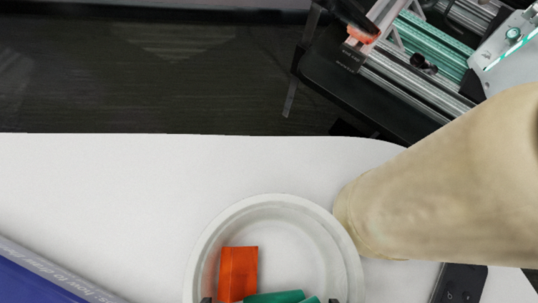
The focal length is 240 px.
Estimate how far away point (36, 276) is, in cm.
20.3
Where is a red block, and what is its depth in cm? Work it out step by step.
Pixel: (237, 289)
Endpoints: (219, 273), (256, 275)
Size in the image = sqrt((256 - 219)^2 + (275 - 273)^2) = 37 px
Physical size: about 3.7 cm
Distance from the camera = focal length * physical size / size in the image = 240 * 3.7 / 37 = 24.0 cm
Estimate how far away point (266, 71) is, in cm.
128.9
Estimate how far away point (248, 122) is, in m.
1.18
